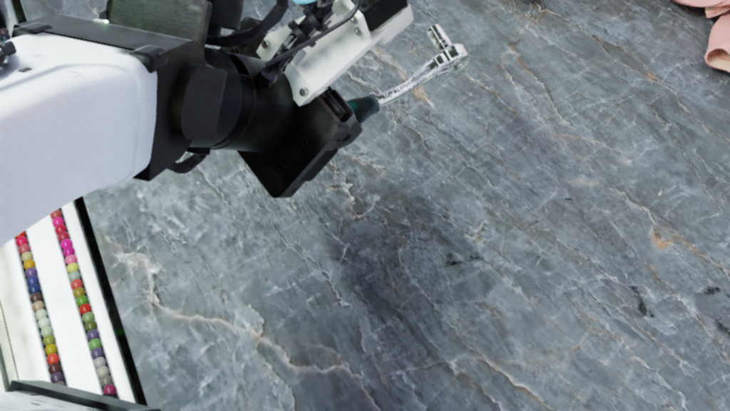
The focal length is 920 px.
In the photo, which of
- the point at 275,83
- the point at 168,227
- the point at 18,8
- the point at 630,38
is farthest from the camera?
the point at 18,8

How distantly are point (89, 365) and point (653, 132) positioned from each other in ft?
1.613

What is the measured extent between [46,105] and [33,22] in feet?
0.334

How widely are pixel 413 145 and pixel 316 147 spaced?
0.738 ft

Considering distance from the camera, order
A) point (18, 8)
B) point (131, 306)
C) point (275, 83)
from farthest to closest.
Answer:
point (18, 8)
point (131, 306)
point (275, 83)

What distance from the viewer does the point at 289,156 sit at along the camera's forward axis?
562mm

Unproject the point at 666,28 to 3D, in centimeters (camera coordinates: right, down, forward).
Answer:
(28.3, -16.6, 86.0)

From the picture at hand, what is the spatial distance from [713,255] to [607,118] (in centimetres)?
15.4

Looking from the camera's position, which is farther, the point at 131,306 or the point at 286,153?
the point at 131,306

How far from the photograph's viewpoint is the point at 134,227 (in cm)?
70.9

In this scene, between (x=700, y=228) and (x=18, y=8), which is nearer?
(x=700, y=228)

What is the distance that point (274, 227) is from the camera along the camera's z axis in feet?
2.336

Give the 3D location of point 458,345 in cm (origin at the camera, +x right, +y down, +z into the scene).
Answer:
(6.7, 10.0, 65.3)

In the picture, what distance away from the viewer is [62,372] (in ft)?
2.099

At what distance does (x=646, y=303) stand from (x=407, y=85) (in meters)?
0.239

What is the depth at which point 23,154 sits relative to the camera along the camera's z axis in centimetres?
30.5

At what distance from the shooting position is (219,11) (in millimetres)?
478

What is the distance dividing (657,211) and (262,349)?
330 mm

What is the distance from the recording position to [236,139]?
52.4cm

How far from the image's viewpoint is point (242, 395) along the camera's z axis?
626 millimetres

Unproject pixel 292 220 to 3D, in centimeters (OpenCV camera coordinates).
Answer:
(-5.7, 1.2, 71.7)

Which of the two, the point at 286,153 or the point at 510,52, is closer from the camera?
the point at 286,153

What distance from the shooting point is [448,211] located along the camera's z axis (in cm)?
72.5
